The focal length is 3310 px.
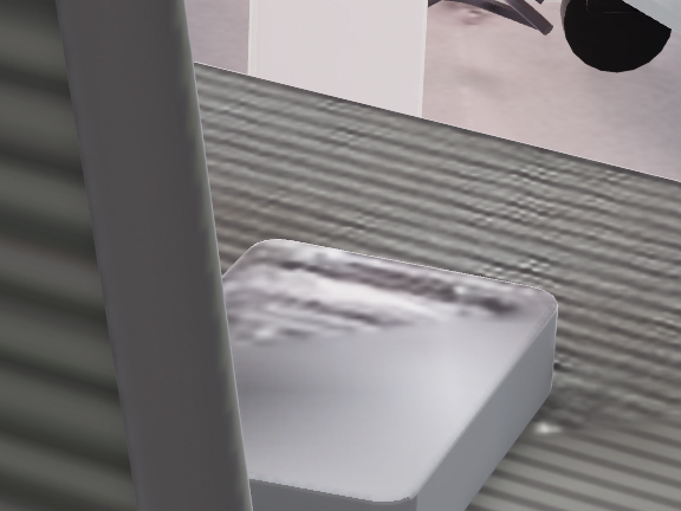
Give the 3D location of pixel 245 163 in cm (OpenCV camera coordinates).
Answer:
(-3.3, -3.2, 116.3)

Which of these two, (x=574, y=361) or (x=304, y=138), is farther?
(x=304, y=138)

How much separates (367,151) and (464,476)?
0.825 feet

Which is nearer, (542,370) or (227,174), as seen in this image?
(542,370)

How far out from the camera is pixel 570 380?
1029 millimetres

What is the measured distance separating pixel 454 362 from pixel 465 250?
0.14 meters

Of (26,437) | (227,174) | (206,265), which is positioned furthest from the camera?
(227,174)

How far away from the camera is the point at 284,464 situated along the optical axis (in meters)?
0.91

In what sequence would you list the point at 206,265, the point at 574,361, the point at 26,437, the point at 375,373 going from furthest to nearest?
the point at 574,361, the point at 375,373, the point at 26,437, the point at 206,265

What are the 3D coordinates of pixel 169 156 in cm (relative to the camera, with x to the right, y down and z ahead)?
(-2.4, -1.4, 46.4)

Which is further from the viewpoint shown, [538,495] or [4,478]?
[538,495]

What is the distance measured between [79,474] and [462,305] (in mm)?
499

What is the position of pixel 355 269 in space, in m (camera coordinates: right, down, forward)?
(0.005, 0.004, 1.024)

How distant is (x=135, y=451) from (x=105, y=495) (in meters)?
0.01

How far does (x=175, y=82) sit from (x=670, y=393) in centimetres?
58.3

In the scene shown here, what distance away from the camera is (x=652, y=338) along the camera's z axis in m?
1.06

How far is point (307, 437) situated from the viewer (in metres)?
0.93

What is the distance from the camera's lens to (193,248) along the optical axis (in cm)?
47.5

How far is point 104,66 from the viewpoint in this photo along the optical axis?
0.45m

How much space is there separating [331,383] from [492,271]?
0.15 metres

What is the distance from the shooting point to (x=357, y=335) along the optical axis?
98.4 centimetres

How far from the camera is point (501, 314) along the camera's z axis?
1.00 meters

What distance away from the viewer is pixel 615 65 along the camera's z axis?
240.7 cm
